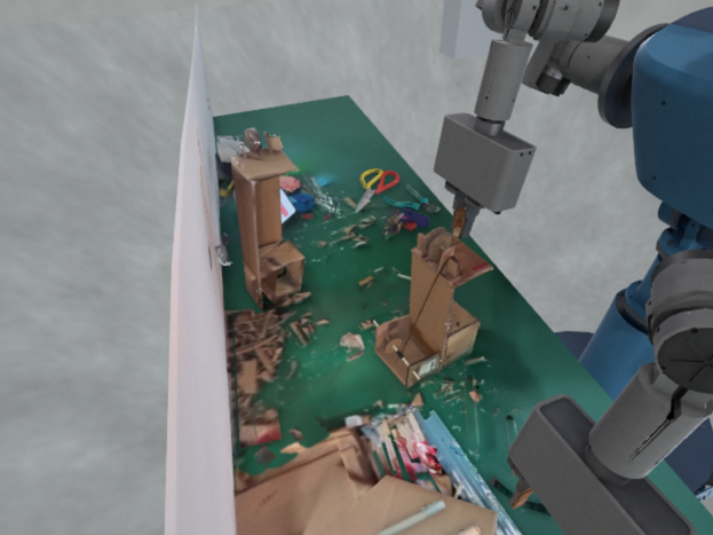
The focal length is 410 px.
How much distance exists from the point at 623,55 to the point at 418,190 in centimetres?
60.9

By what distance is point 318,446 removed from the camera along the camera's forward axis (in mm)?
642

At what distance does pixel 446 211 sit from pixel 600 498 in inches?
33.93

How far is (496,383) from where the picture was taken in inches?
28.26

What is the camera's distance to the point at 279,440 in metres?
0.65

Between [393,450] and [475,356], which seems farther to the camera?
[475,356]

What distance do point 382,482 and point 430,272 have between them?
1.026ft

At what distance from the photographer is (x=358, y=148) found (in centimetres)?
143.9

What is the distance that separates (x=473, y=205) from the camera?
0.58 meters

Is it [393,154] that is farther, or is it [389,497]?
[393,154]

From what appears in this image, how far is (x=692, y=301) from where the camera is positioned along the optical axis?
274mm

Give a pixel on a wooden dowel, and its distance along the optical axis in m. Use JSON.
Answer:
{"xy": [422, 514], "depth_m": 0.548}

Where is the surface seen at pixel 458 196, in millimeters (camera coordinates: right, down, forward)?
(149, -104, 610)

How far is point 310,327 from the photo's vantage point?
2.712 feet

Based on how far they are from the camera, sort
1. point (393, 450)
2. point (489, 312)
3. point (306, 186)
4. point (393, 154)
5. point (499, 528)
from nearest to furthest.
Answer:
point (499, 528) → point (393, 450) → point (489, 312) → point (306, 186) → point (393, 154)

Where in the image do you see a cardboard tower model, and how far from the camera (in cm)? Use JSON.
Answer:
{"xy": [433, 258], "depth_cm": 61.4}

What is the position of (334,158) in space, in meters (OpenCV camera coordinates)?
(-0.073, -0.362, 1.385)

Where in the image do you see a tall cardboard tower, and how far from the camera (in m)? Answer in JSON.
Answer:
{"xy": [264, 202], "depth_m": 0.800}

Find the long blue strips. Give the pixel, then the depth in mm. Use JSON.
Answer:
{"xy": [434, 431], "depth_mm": 651}

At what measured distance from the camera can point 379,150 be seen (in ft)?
4.66

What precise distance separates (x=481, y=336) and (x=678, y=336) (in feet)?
1.78

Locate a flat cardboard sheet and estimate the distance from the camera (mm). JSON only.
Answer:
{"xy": [288, 508], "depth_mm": 572}
